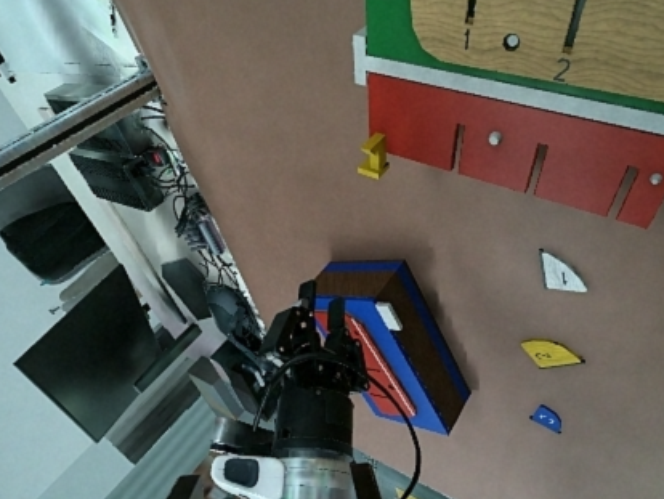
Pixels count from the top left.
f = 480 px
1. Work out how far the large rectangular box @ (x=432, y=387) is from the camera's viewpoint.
81.1cm
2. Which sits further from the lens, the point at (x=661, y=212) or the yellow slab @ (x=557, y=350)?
The yellow slab @ (x=557, y=350)
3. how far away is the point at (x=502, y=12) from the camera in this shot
37.6cm
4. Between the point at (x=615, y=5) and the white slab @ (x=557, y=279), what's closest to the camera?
The point at (x=615, y=5)
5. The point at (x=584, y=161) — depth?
41.5cm
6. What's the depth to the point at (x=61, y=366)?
113.8cm
